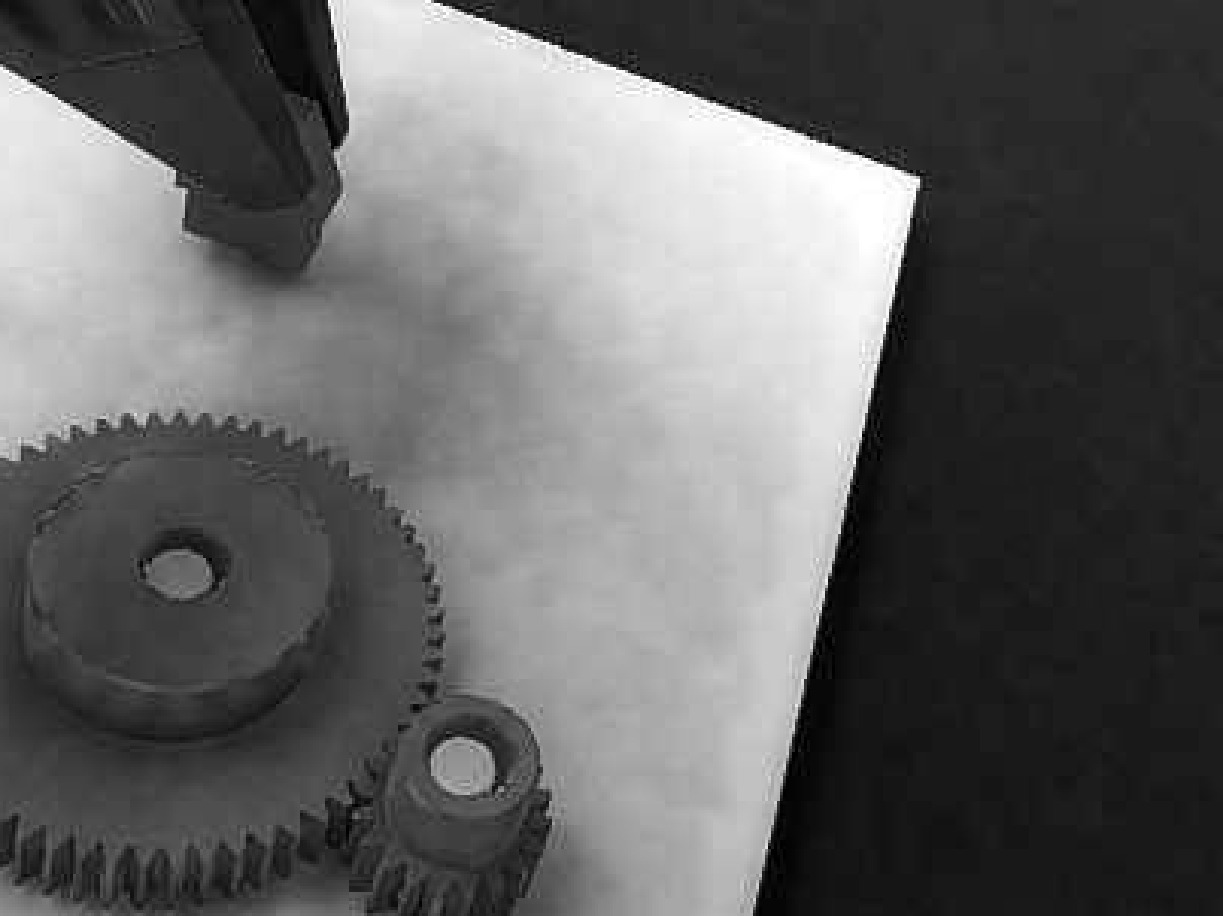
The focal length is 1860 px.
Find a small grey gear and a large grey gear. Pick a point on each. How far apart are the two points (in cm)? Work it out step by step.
Small grey gear: at (462, 847), depth ≈ 20.2 cm
Large grey gear: at (50, 662), depth ≈ 20.4 cm
Offset in the image plane ≈ 5.0 cm
Depth offset = 20.4 - 20.2 = 0.2 cm
Total distance = √(offset in the image plane² + depth offset²) = √(5.0² + 0.2²) = 5.0 cm
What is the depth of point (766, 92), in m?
0.356
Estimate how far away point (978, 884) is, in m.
0.244
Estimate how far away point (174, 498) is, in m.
0.218
